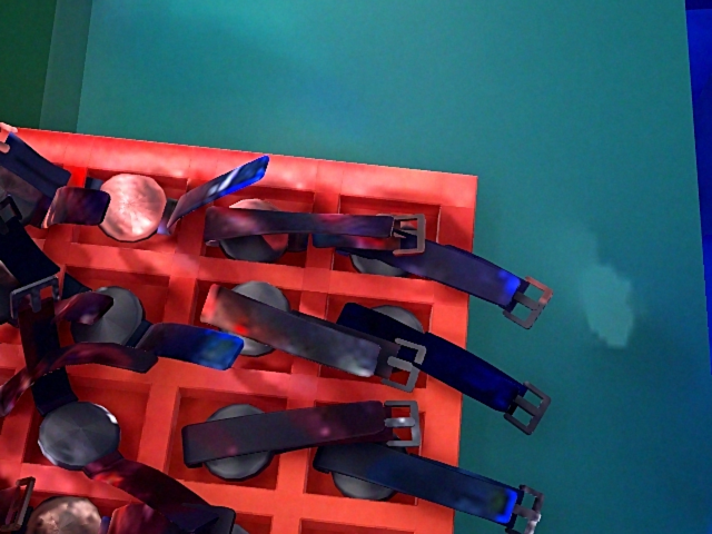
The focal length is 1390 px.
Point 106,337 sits 793 mm from the camera.
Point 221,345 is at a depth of 709 mm.
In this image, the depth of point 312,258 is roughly 821 mm.
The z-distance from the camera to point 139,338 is 790 mm.
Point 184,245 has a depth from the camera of 822 mm.
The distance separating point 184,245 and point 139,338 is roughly 66 mm.
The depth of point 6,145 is 810 mm.
